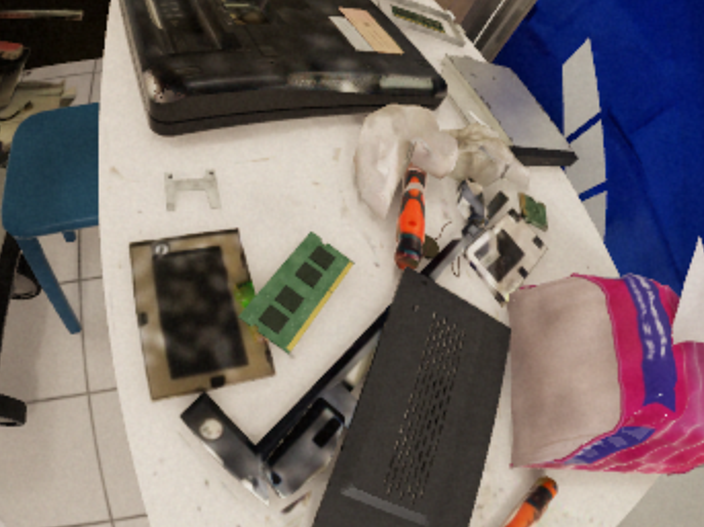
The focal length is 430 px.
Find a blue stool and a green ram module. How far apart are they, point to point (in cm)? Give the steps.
Blue stool: at (40, 160), depth ≈ 56.0 cm
Green ram module: at (296, 294), depth ≈ 20.6 cm
Offset in the image plane ≈ 54.2 cm
Depth offset = 56.0 - 20.6 = 35.4 cm
Distance = sqrt(offset in the image plane^2 + depth offset^2) = sqrt(54.2^2 + 35.4^2) = 64.7 cm
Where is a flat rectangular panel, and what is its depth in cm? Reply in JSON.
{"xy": [169, 279], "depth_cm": 18.9}
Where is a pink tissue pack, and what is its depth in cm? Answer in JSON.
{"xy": [663, 409], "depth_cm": 15.6}
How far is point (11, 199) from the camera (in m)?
0.520
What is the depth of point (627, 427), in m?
0.165
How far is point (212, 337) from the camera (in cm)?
18.6
